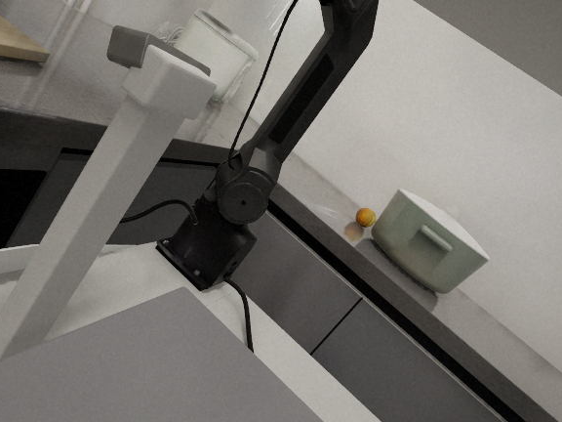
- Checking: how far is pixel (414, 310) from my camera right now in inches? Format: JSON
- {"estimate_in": 33.6}
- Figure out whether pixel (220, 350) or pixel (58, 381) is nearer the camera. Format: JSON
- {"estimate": "pixel (58, 381)"}
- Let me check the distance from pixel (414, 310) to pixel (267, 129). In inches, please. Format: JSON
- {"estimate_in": 20.3}
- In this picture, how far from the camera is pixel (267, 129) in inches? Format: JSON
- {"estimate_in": 20.6}
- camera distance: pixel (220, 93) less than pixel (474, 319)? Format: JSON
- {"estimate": false}
